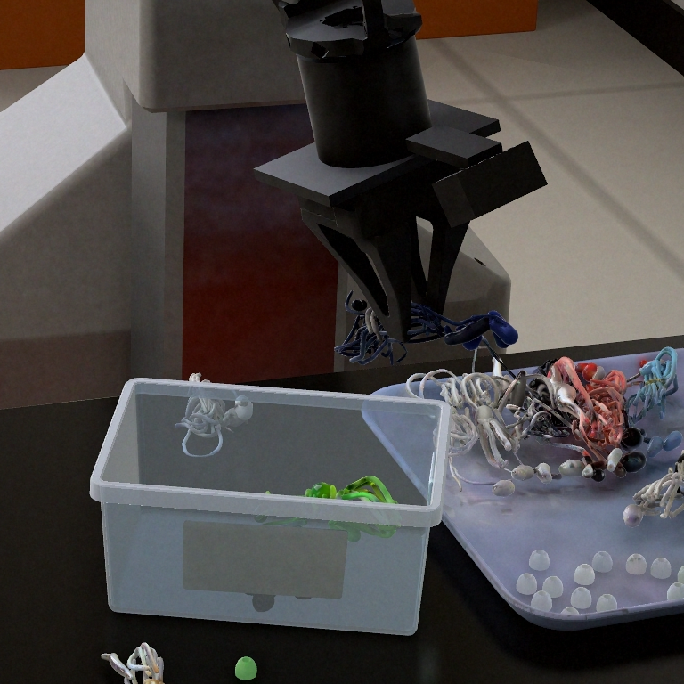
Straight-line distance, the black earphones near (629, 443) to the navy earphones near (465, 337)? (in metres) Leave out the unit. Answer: 0.21
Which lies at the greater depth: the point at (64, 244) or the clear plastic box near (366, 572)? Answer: point at (64, 244)
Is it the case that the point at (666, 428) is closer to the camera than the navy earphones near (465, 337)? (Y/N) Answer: N.
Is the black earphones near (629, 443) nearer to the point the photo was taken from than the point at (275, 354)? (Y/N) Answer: Y.
